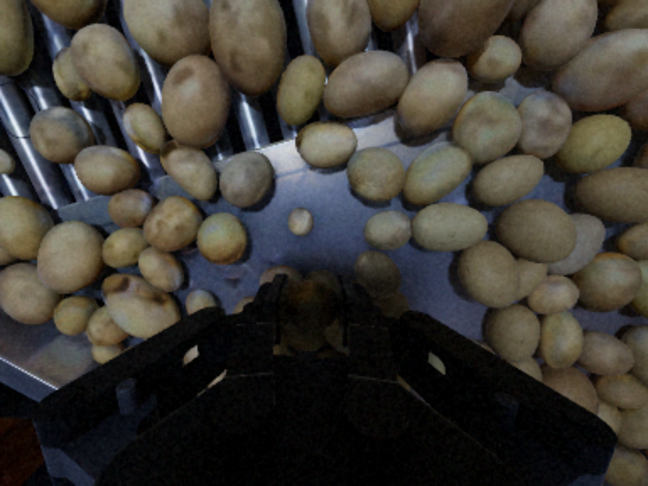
Query: What's the range from the camera to the surface at (198, 407)?
Result: 2.5 inches
Query: Judging from the image, how far is the surface at (620, 414) from the surface at (507, 355)?
Result: 4.8 inches
Query: What distance is the surface at (507, 355) from the camera at?
Result: 8.7 inches
Query: From the viewpoint of this shot, is the surface at (140, 316) under 15 inches away?
Result: Yes
Query: Give the depth of the surface at (171, 16) relative to the camera.
Result: 6.0 inches
Query: Taking 20 inches as the threshold, is the surface at (544, 367) beyond it from the camera?
Result: No
Query: Work out how far the surface at (429, 196) is from the camera's viewpoint.
Result: 7.2 inches
Query: Guess how far the surface at (620, 414) is from the lens.
Result: 9.9 inches
